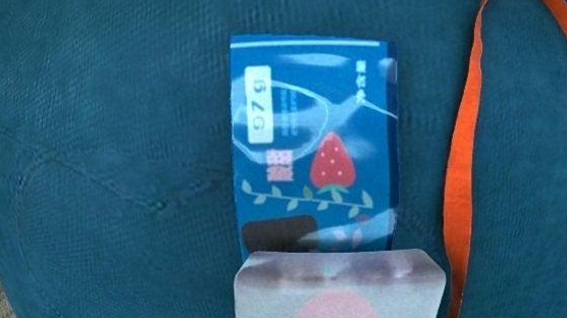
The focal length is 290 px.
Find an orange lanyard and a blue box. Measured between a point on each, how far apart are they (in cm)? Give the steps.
Orange lanyard: at (455, 251), depth ≈ 12.7 cm
Blue box: at (300, 159), depth ≈ 9.2 cm
Offset across the image ≈ 8.7 cm
Depth offset = 12.7 - 9.2 = 3.5 cm
Total distance = sqrt(offset across the image^2 + depth offset^2) = sqrt(8.7^2 + 3.5^2) = 9.4 cm
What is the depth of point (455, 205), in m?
0.130
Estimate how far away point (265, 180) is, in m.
0.092
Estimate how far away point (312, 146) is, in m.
0.091
